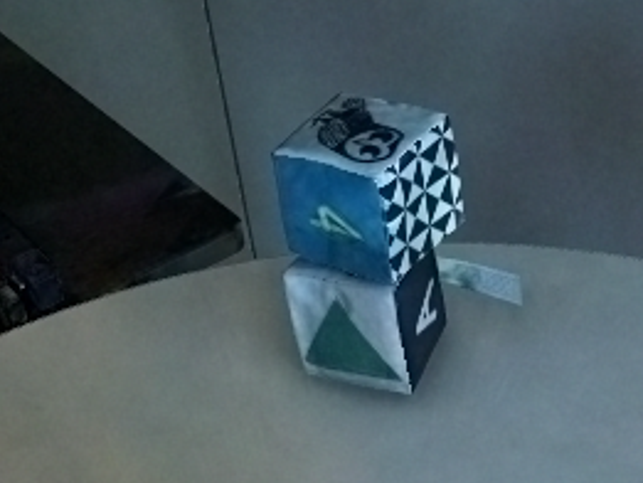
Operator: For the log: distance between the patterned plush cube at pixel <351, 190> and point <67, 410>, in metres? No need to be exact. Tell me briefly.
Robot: roughly 0.25m
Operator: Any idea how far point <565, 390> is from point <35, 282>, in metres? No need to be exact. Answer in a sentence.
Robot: They're about 0.42m apart.
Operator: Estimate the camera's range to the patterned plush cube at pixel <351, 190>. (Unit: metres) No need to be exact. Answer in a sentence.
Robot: The depth is 1.05m.
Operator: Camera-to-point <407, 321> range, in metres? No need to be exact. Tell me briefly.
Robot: Around 1.10m.
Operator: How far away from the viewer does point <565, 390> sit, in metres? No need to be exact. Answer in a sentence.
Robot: It's 1.11m away.
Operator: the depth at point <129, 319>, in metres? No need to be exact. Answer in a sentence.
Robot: The depth is 1.23m.
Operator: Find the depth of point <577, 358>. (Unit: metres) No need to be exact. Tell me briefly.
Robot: Depth: 1.13m.
